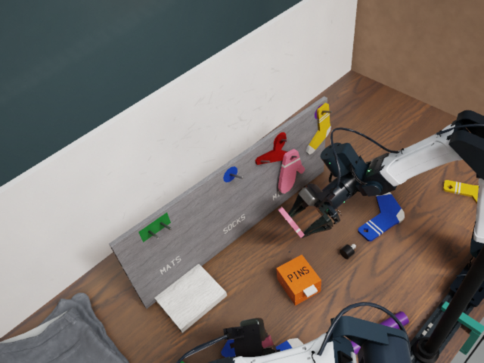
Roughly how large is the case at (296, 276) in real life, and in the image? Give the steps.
Actual size ≈ 10.6 cm
Edges: (287, 262), (310, 297)
Size in the image = √((310 − 287)² + (297 − 262)²) = 42 px
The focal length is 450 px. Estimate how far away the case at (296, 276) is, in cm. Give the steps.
Depth = focal length × actual size / size in the image = 450 × 10.6 / 42 = 113.6 cm
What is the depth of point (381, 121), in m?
1.533
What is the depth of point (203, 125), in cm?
129.1
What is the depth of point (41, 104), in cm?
109.9
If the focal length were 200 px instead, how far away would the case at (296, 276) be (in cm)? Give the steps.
Depth = focal length × actual size / size in the image = 200 × 10.6 / 42 = 50.5 cm
